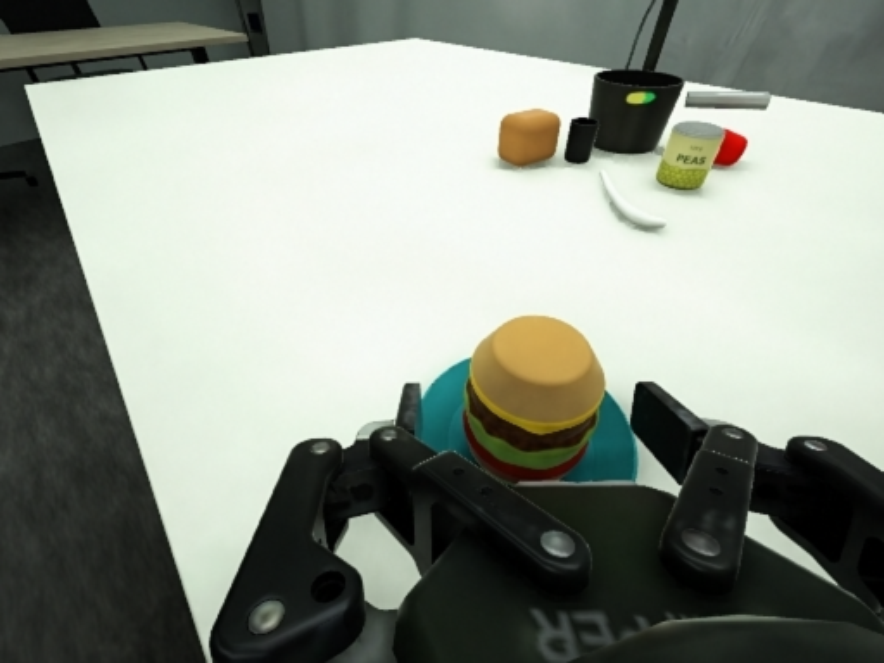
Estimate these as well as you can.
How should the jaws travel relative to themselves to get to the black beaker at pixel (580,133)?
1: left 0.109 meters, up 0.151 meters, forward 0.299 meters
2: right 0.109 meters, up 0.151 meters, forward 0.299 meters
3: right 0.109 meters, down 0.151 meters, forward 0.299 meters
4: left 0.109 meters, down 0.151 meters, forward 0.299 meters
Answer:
2
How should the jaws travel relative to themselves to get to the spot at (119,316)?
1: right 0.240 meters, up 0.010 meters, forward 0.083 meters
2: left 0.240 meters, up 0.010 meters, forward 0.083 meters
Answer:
2
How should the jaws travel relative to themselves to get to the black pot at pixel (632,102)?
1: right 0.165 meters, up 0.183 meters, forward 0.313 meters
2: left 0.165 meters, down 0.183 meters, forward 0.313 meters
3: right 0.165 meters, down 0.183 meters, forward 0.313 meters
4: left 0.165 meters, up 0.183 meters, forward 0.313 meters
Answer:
1
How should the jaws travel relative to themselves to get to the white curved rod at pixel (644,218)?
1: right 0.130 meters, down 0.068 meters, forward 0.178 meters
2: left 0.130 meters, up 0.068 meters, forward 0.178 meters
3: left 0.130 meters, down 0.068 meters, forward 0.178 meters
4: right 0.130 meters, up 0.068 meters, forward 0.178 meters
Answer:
4
